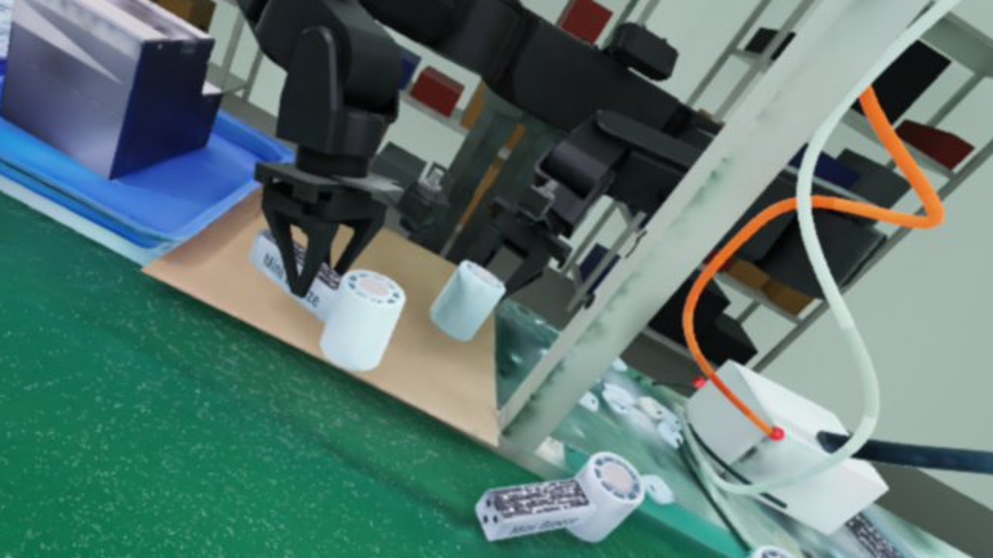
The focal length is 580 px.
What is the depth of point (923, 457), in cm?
63.1
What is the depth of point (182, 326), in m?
0.490
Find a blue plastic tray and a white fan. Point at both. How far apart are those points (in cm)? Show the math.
Blue plastic tray: pixel (152, 202), depth ≈ 56.9 cm
White fan: pixel (472, 306), depth ≈ 55.5 cm
Offset across the image ≈ 33.0 cm
Depth offset = 56.9 − 55.5 = 1.4 cm
Straight-line distance = √(offset across the image² + depth offset²) = √(33.0² + 1.4²) = 33.0 cm
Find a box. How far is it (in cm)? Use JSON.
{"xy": [74, 37], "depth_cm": 51.0}
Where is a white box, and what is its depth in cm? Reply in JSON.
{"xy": [823, 491], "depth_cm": 66.9}
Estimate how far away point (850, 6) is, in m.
0.351
